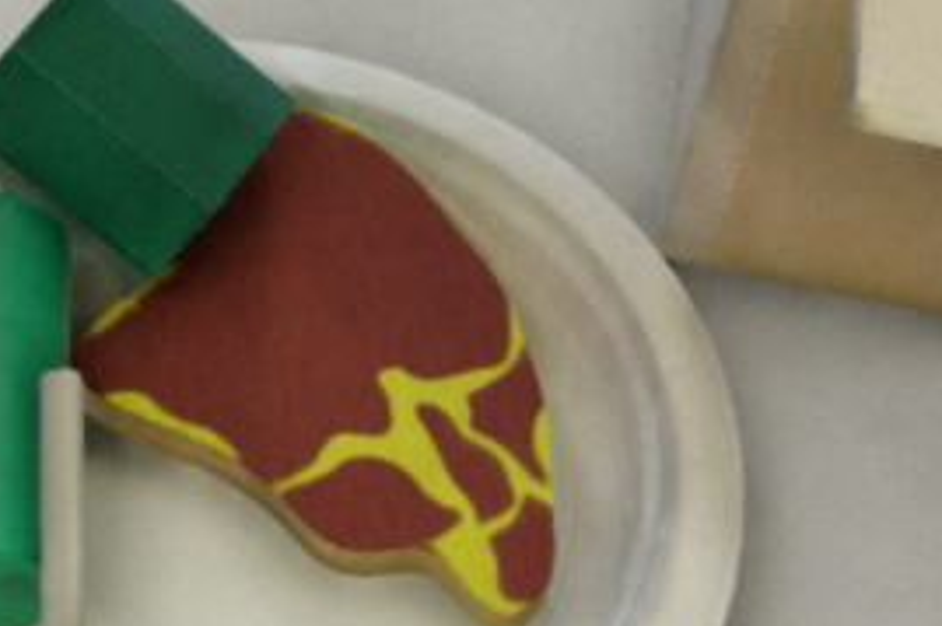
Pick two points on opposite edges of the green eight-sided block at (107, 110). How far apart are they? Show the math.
Actual span ≈ 4.0 cm
Edges: (17, 35), (220, 203)
Apparent span = √((220 − 17)² + (203 − 35)²) = 264 px
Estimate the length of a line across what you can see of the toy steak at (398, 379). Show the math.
Actual span ≈ 5.2 cm
Edges: (273, 513), (496, 276)
Apparent span = √((496 − 273)² + (513 − 276)²) = 325 px
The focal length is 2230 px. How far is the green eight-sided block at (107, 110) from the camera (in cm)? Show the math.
Depth = focal length × actual span / apparent span = 2230 × 4.0 / 264 = 33.8 cm
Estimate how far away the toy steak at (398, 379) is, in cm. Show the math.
Depth = focal length × actual span / apparent span = 2230 × 5.2 / 325 = 35.7 cm
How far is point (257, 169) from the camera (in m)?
0.368
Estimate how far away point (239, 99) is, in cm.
34.6
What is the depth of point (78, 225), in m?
0.345
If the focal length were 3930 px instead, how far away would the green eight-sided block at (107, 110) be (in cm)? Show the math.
Depth = focal length × actual span / apparent span = 3930 × 4.0 / 264 = 59.5 cm
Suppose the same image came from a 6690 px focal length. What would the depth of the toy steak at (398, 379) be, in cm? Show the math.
Depth = focal length × actual span / apparent span = 6690 × 5.2 / 325 = 107.0 cm
